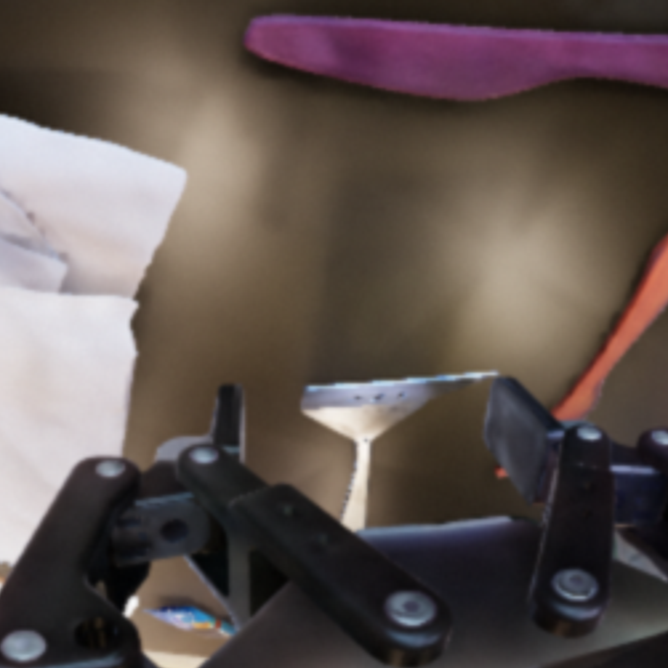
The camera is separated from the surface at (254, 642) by 7.1 centimetres.
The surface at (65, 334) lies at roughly 17.8 centimetres from the camera.
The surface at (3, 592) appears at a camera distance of 6.9 centimetres.
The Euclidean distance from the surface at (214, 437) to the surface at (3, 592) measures 6.3 centimetres.
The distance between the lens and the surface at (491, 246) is 18.8 centimetres.
